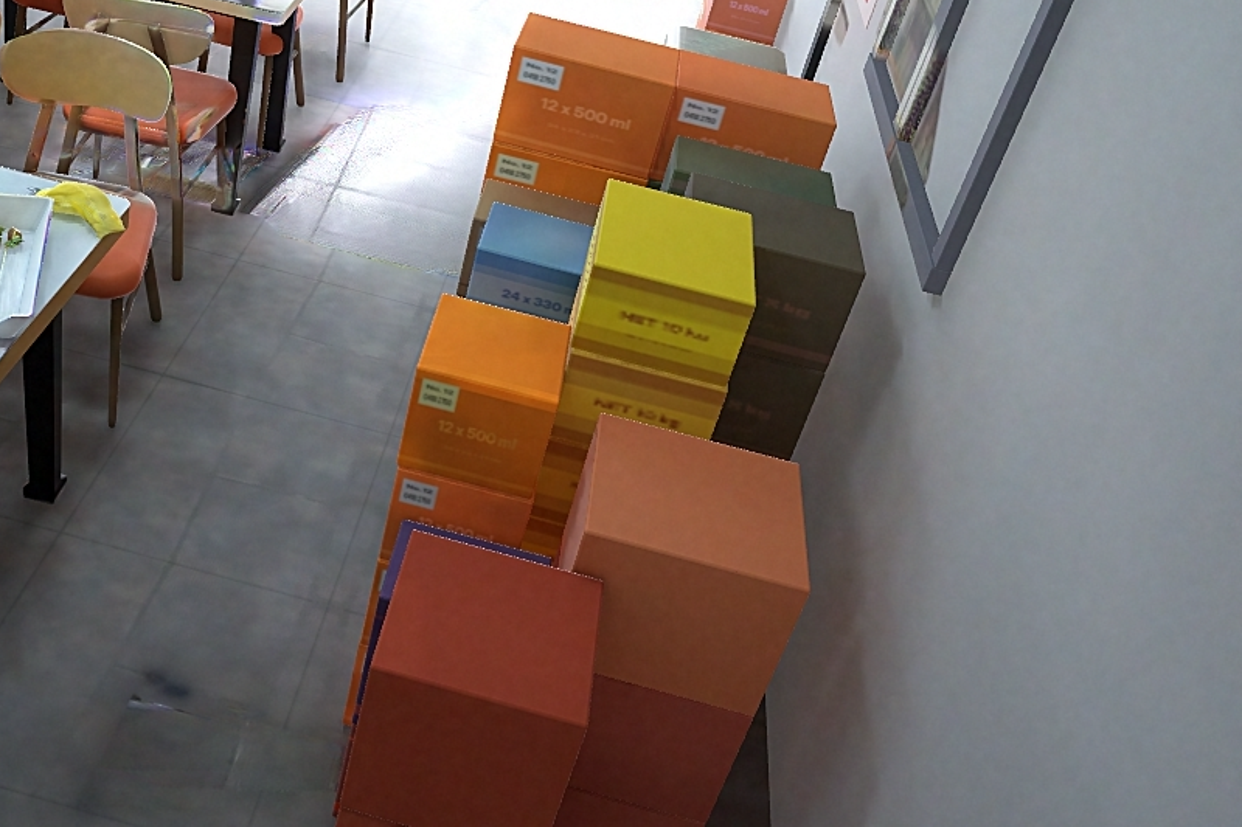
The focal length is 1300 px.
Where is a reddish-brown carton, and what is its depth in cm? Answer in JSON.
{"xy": [475, 624], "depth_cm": 183.2}
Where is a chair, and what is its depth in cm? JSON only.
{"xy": [114, 69], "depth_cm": 312.0}
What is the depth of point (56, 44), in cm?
308.9
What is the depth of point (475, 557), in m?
1.95
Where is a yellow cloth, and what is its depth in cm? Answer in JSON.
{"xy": [84, 200], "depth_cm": 251.0}
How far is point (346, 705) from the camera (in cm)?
249.1
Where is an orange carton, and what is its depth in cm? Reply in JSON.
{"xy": [482, 408], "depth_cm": 210.8}
